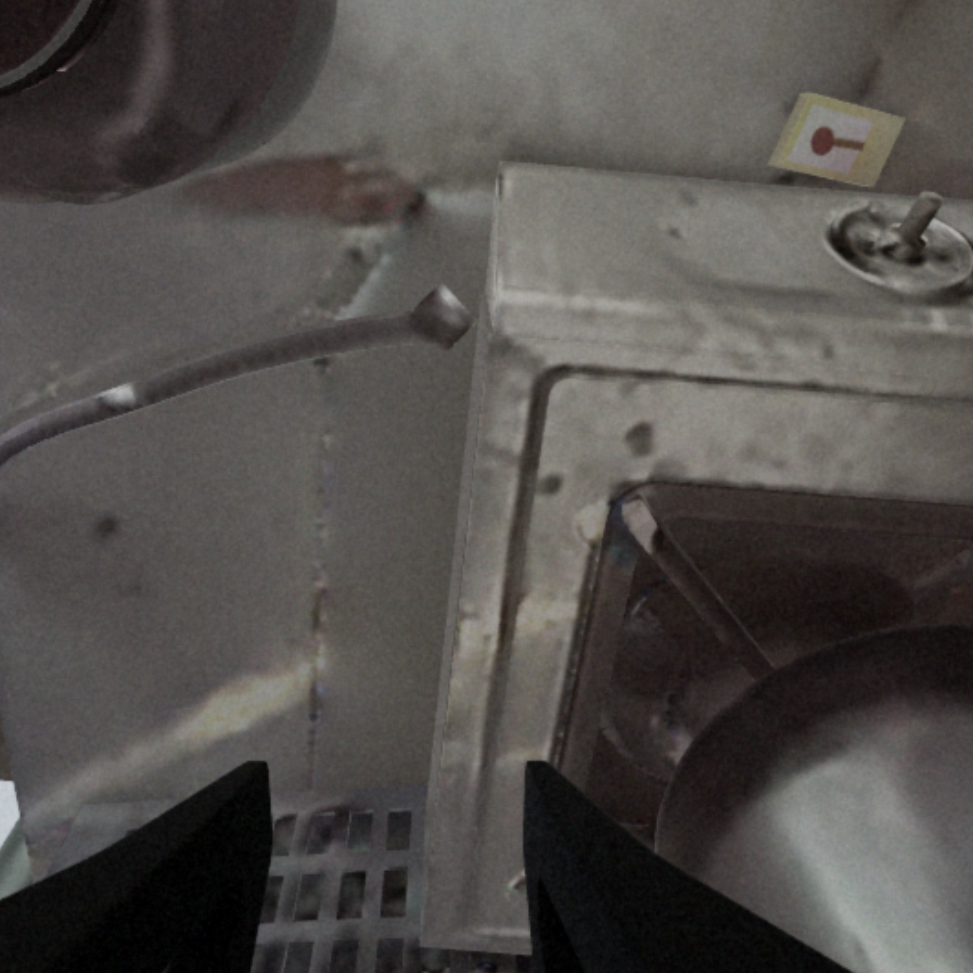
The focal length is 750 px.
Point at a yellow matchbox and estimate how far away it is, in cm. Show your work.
Pixel: (834, 138)
Edge pixels: (784, 127), (888, 155)
Span in pixels = √((888 - 784)² + (155 - 127)²) = 108 px
Real span ≈ 4.8 cm
Depth = focal length · real span / span in pixels = 750 · 4.8 / 108 = 33.3 cm
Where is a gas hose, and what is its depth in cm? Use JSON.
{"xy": [280, 350], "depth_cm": 27.9}
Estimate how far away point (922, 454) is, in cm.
26.3
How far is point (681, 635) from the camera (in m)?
0.334
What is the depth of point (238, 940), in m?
0.086
